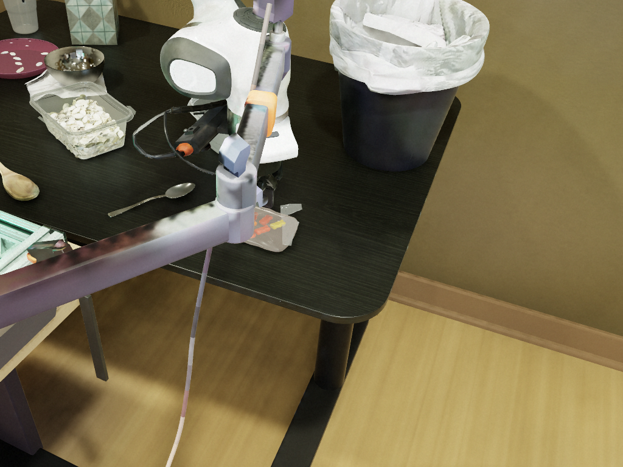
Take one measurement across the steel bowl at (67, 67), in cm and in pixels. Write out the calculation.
Actual span ~ 11.7 cm
Edges: (46, 68), (104, 61)
Apparent span = sqrt((104 - 46)**2 + (68 - 61)**2) = 58 px
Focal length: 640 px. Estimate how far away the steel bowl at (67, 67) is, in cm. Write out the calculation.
Distance from the camera = focal length * actual span / apparent span = 640 * 11.7 / 58 = 129.1 cm
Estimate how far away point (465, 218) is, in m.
1.711
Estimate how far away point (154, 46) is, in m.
1.579
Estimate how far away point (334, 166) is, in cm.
123.0
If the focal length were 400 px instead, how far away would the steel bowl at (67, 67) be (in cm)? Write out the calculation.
Distance from the camera = focal length * actual span / apparent span = 400 * 11.7 / 58 = 80.7 cm
